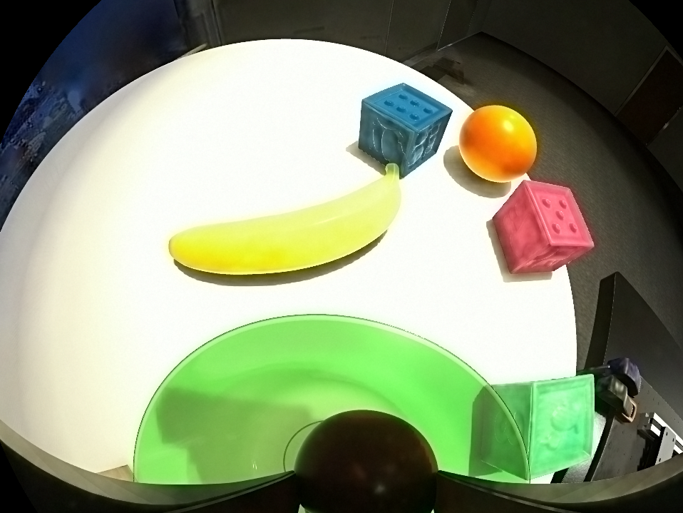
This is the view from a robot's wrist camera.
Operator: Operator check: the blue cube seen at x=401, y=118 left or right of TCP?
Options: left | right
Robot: right
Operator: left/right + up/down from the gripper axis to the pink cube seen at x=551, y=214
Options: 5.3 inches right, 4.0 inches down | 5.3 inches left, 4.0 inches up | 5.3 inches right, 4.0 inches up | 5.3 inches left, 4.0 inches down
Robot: 5.3 inches right, 4.0 inches up
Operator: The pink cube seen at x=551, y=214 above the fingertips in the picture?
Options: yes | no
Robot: yes
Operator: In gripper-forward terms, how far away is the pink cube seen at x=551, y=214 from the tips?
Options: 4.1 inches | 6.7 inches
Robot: 4.1 inches
